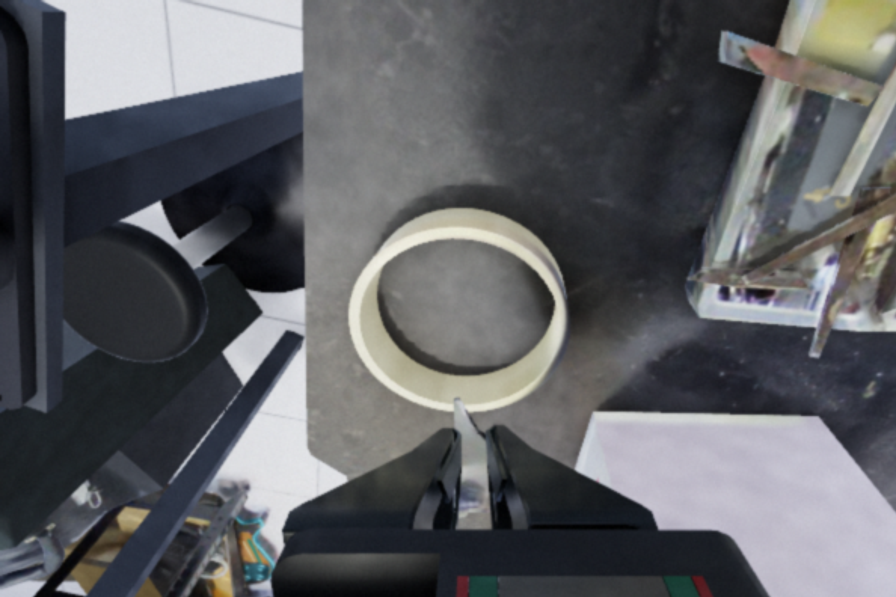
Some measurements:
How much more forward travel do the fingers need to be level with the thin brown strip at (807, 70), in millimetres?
roughly 52 mm
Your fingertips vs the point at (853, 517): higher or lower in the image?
higher
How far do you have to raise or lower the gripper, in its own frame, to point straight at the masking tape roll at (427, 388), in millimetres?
26 mm down
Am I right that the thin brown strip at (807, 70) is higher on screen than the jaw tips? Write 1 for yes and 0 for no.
1
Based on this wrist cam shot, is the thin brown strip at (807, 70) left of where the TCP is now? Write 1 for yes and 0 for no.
0
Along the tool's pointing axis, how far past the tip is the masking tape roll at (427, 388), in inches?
roughly 3.8 in
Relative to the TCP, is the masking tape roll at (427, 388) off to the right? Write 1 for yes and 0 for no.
0
